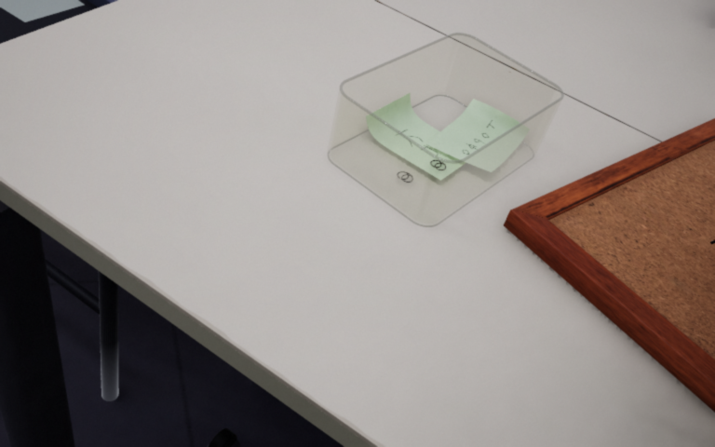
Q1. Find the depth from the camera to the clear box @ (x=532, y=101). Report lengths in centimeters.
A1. 57.6 cm

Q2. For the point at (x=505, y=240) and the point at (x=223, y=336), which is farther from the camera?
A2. the point at (x=505, y=240)

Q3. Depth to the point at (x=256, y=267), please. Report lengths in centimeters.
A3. 44.5 cm

